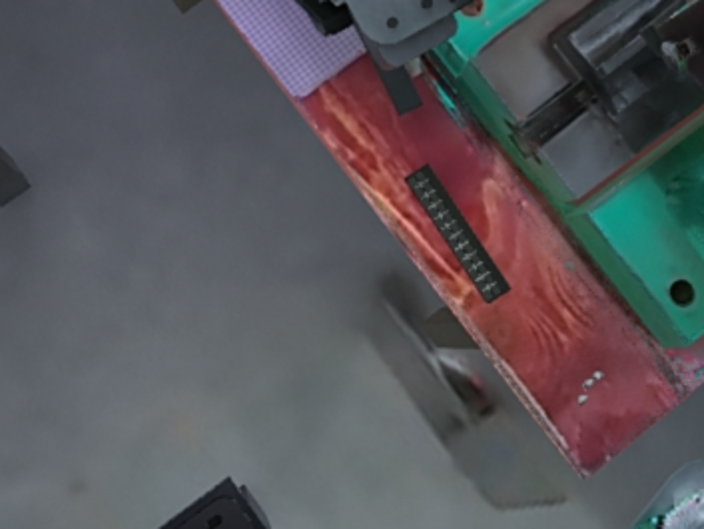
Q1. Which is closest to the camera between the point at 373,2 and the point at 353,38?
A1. The point at 373,2

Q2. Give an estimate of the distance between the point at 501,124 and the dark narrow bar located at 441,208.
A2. Roughly 6.5 centimetres

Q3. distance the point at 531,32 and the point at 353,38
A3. Roughly 11.4 centimetres

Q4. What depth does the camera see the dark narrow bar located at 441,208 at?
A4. Roughly 84.5 centimetres

